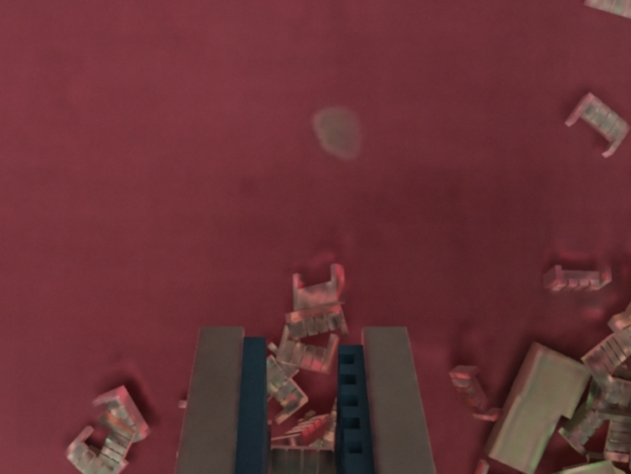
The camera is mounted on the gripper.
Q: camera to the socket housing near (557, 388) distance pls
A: 20.7 cm.
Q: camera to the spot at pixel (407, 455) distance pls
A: 11.4 cm.
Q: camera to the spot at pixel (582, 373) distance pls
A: 20.7 cm.
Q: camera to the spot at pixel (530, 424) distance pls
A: 20.8 cm.
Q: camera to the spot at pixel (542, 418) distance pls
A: 20.8 cm.
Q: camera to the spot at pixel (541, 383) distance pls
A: 20.7 cm.
